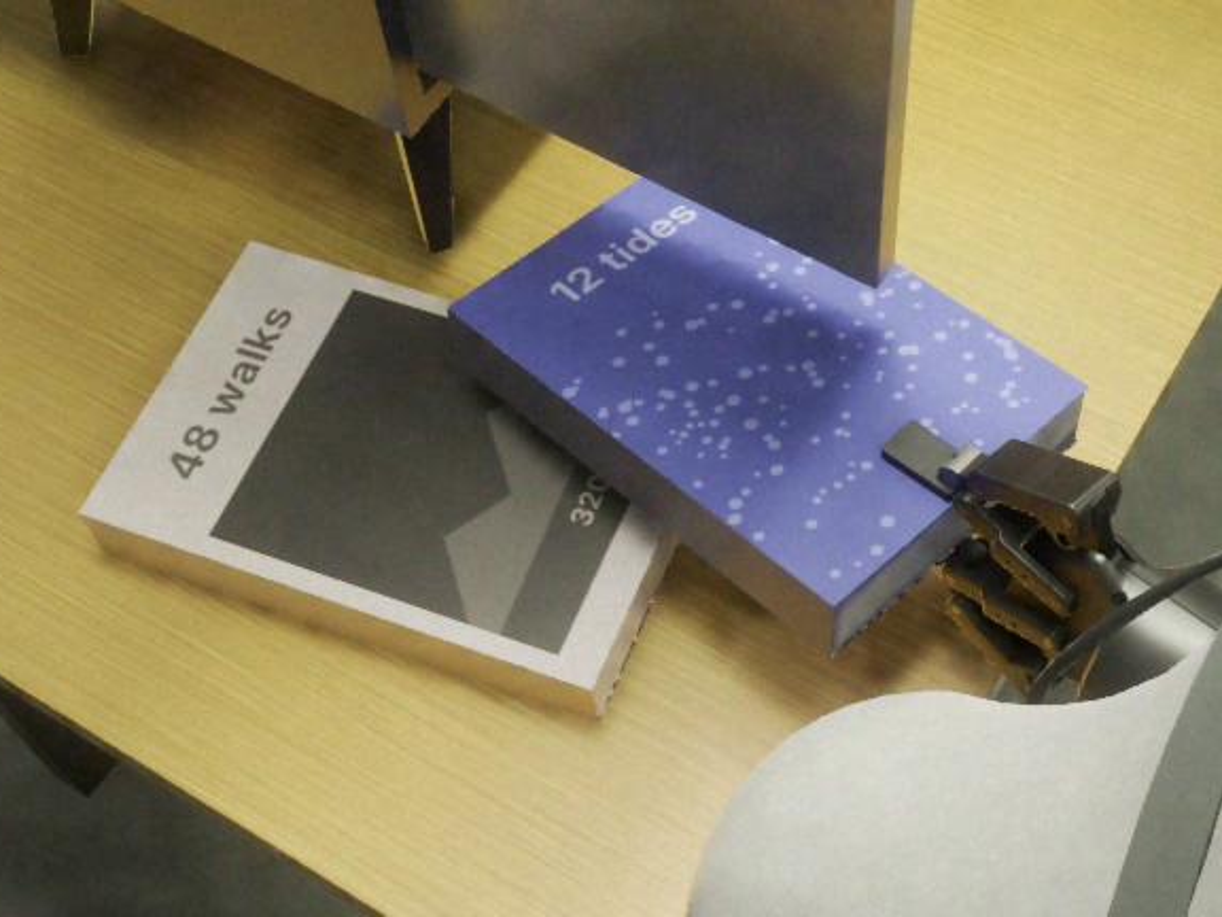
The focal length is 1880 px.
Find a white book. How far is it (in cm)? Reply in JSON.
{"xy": [552, 580], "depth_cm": 85.6}
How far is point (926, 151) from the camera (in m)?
1.021
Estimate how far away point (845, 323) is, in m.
0.851
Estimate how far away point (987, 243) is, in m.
0.986
